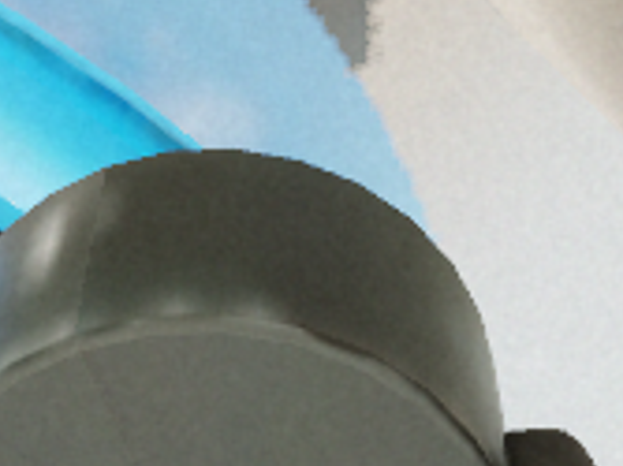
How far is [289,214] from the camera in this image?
0.336 feet

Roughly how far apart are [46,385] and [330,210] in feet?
0.057

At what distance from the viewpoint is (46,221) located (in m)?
0.106

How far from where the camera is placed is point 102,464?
95 millimetres

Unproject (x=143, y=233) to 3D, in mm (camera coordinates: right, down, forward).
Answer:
(-7, 0, 100)

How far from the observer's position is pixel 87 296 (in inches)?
3.78

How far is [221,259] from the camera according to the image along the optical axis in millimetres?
97

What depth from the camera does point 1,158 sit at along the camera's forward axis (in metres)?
0.226

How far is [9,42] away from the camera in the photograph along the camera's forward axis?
225mm

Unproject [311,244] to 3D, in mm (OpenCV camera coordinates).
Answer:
(0, 0, 100)

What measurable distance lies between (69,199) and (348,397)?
20 millimetres

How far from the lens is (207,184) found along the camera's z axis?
104 mm

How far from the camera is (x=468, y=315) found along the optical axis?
10.8 cm

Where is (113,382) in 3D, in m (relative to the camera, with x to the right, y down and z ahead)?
(-0.008, 0.006, 0.094)
